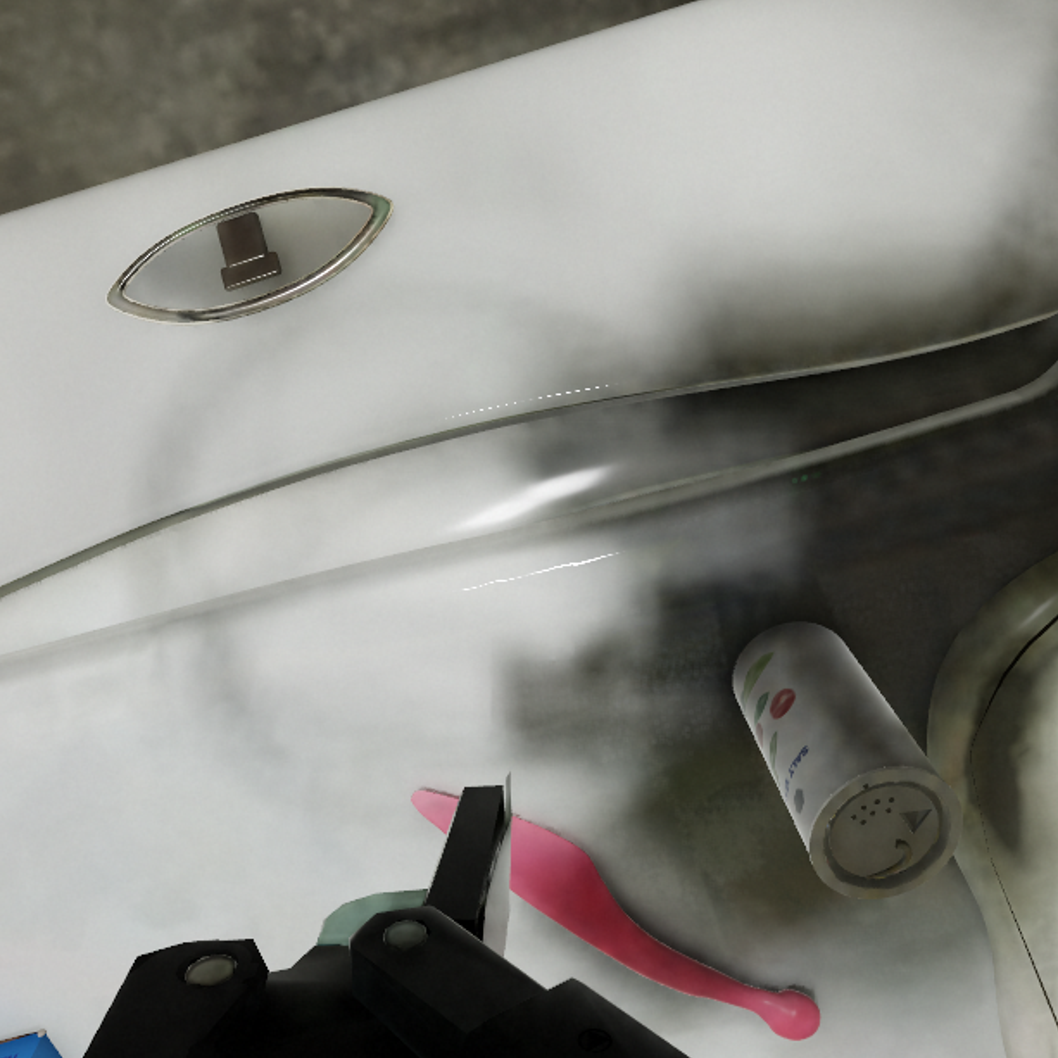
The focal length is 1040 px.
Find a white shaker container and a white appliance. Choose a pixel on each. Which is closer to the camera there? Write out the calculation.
White shaker container: pixel (853, 734), depth ~ 28.2 cm
White appliance: pixel (741, 128), depth ~ 33.3 cm
Compare the depths: 28.2 < 33.3
Closer: white shaker container
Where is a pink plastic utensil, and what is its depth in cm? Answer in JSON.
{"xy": [594, 917], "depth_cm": 37.3}
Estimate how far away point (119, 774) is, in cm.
34.4
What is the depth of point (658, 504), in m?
0.339
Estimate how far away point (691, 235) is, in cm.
32.9
